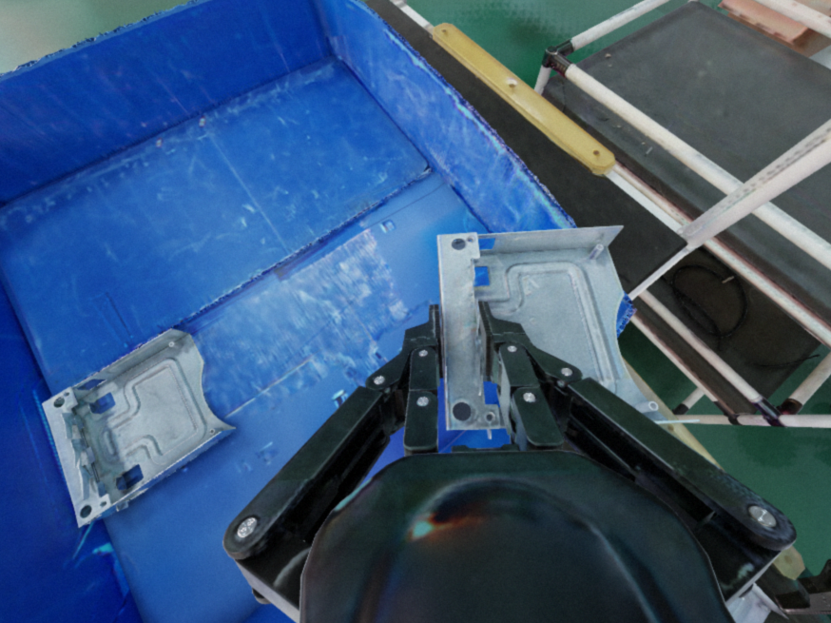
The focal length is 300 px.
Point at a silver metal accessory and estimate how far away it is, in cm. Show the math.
Position in the image: (176, 430)
Endpoints: (99, 370), (162, 479)
Apparent size = √((162 − 99)² + (479 − 370)²) = 126 px
Actual size ≈ 11.4 cm
Distance = focal length × actual size ÷ apparent size = 300 × 11.4 ÷ 126 = 27.1 cm
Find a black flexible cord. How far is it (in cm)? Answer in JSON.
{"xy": [671, 283], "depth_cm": 96.4}
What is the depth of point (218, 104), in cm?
36.5
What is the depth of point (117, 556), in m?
0.24
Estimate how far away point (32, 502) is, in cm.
22.2
